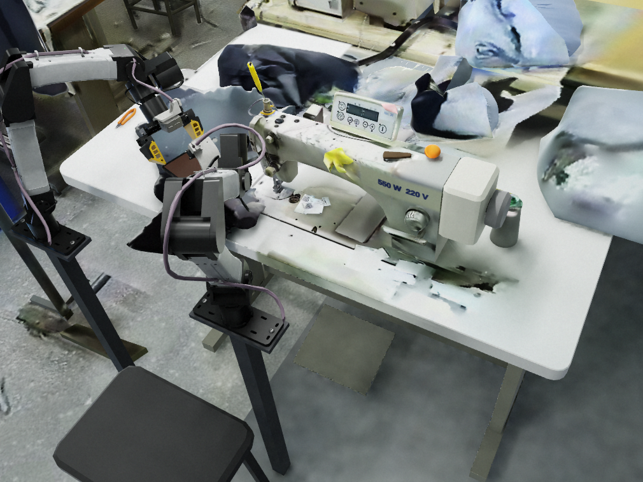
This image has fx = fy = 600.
Question: Guess how far the cream machine control panel at 347,105 is from the lens. I need it in metres.
Answer: approx. 1.31 m

Question: Which object has the greater depth, the white bag at 470,102 or the yellow scrap at 338,153?
Answer: the white bag

Question: How far does the camera sit from the gray sewing machine handwheel at 501,208, in metres?
Answer: approx. 1.20 m

Question: please estimate depth for the surface at 615,128
I need it in metres.
Answer: approx. 1.43 m

Question: Looking at this photo, is the surface at 250,297 farther from the camera than the surface at 281,434? (Y/N)
Answer: N

Question: Estimate the true distance between the cream machine control panel at 347,105 and the yellow scrap at 338,153. I need it in metres.
Answer: approx. 0.11 m

Question: So how far away from us is the surface at 261,123 in this picture, in metres?
Answer: approx. 1.37 m

Question: Guess how far the surface at 497,121 is from the lens. I need it in metres.
Answer: approx. 1.69 m

